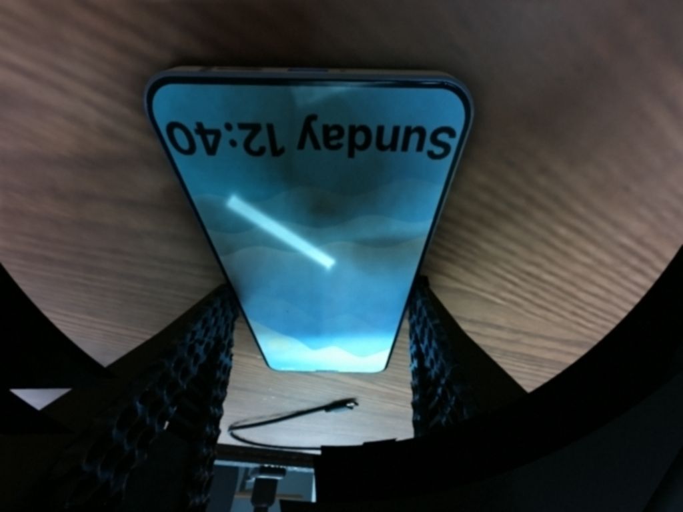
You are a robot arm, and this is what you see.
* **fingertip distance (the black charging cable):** 8.4 inches
